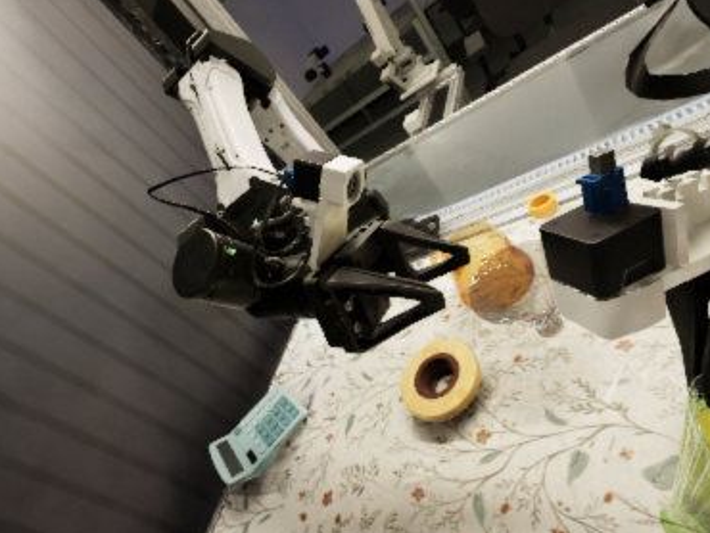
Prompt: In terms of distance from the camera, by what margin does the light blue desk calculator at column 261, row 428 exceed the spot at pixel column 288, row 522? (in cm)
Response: 12.3

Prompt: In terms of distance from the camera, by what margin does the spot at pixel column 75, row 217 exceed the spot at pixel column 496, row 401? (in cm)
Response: 20.3

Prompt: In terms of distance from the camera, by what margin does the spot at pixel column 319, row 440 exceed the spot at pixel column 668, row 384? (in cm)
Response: 21.9

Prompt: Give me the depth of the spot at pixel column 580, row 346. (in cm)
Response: 40.1

